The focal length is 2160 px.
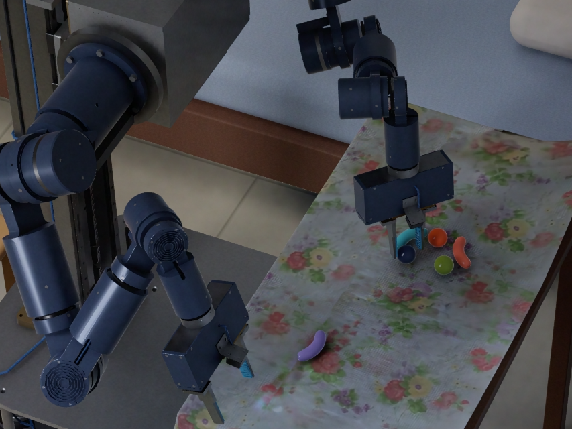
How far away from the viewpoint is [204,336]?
10.323 feet

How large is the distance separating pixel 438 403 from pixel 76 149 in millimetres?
731

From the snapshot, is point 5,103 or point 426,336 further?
point 5,103

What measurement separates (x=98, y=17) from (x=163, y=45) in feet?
0.37

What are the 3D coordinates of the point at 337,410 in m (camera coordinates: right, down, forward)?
(0.081, 0.309, 3.402)

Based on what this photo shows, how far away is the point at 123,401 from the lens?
3861mm

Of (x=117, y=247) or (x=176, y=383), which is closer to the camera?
(x=176, y=383)

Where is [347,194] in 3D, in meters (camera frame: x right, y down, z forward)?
(0.107, -0.036, 3.753)

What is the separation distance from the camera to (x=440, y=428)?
10.999ft

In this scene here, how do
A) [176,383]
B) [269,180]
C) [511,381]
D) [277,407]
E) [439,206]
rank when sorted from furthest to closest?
[269,180], [511,381], [439,206], [277,407], [176,383]

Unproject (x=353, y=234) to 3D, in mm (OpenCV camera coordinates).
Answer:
(116, 34, 3682)

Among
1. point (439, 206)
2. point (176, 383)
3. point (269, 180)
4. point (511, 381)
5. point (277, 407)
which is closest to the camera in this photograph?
point (176, 383)

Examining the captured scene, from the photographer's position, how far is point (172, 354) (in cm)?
312.0

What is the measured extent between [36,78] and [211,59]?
12.15 inches

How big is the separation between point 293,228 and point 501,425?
70.5 cm

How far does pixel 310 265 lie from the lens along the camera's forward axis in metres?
3.63

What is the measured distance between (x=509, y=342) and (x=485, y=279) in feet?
0.52

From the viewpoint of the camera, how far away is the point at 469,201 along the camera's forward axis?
3735 mm

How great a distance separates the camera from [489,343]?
348.4 centimetres

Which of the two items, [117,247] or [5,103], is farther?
[5,103]

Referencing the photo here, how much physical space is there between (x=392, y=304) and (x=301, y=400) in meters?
0.26

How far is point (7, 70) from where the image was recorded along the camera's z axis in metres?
3.60

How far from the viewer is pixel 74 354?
10.366ft
